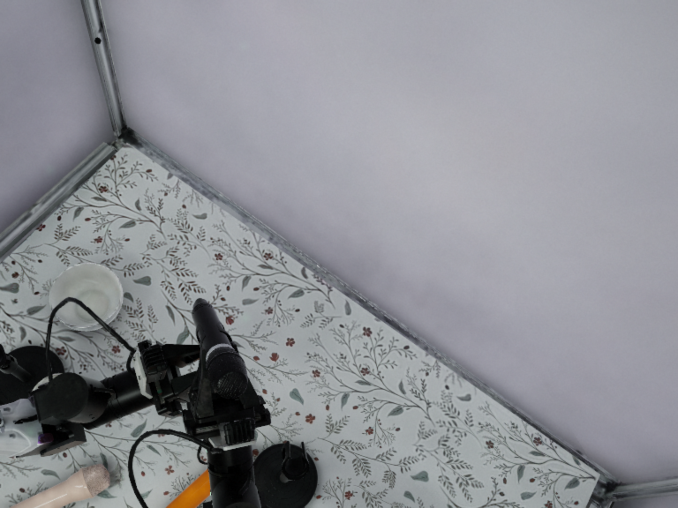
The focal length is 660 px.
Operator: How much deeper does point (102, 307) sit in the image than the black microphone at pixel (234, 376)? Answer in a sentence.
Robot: Depth difference is 0.44 m.
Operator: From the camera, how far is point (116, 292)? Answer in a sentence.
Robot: Its depth is about 1.17 m.
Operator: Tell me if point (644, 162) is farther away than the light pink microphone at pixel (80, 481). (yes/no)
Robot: no
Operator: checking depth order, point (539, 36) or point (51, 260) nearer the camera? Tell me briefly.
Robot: Going with point (539, 36).
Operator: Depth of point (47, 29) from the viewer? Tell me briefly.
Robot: Around 1.01 m.
